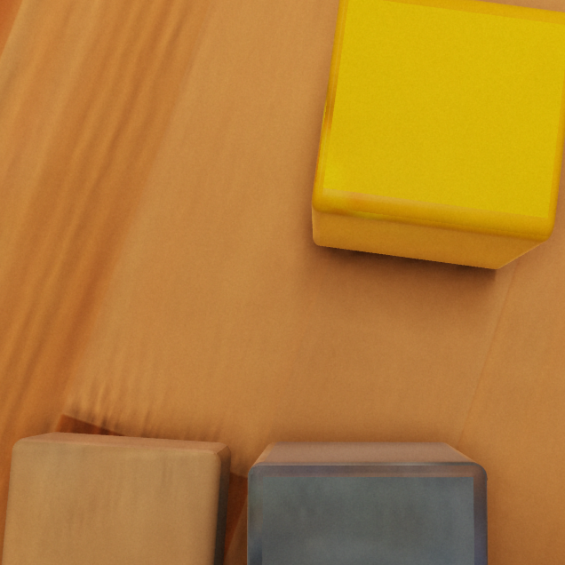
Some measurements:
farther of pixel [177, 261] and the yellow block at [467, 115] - Pixel [177, 261]
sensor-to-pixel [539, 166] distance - 9.5 cm
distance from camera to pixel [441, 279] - 12.4 cm
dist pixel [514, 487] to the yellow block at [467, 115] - 5.9 cm
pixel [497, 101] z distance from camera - 9.6 cm
